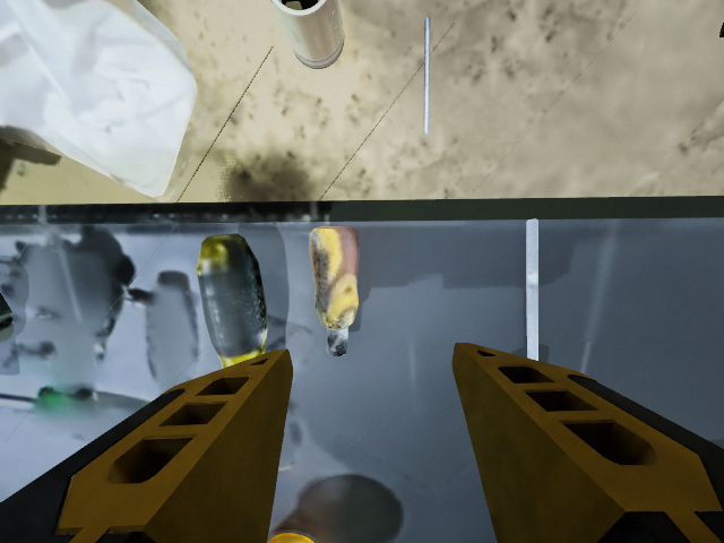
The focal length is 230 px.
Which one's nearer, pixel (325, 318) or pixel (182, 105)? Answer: pixel (325, 318)
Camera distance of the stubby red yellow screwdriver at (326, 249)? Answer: 0.123 metres
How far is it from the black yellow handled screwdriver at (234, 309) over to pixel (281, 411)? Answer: 0.074 metres
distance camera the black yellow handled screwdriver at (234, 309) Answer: 0.133 metres
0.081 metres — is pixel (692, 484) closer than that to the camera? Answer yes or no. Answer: yes
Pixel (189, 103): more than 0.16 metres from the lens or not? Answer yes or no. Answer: yes
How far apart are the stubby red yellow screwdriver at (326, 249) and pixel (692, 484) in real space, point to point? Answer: 0.120 metres
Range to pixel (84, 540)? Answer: 0.030 metres
